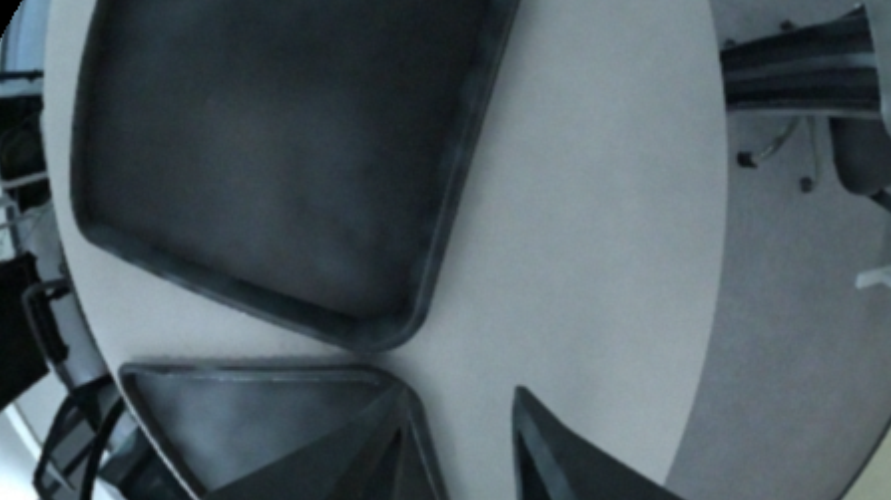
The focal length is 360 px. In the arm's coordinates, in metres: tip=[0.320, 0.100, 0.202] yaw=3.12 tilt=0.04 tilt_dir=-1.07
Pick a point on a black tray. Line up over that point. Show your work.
Black tray: at (333, 114)
Going straight down, the gripper lands at: (469, 264)
Error right in the image ≈ -0.088 m
Error up in the image ≈ 0.101 m
Image right, in the arm's axes = (cos(yaw), sin(yaw)) = (cos(3.12), sin(3.12)) = (-1.000, 0.022)
Image up, in the arm's axes = (-sin(yaw), cos(yaw)) = (-0.022, -1.000)
Move = error right × image right + error up × image up = -0.088 × (-1.000, 0.022) + 0.101 × (-0.022, -1.000) = (0.086, -0.103) m
Target = tip + move = (0.320, 0.100) + (0.086, -0.103) = (0.406, -0.003) m
Distance to move = √(0.086² + (-0.103)²) = 0.134 m
Lined up already (within 0.02 m)? 0.134 ≥ 0.02, so no
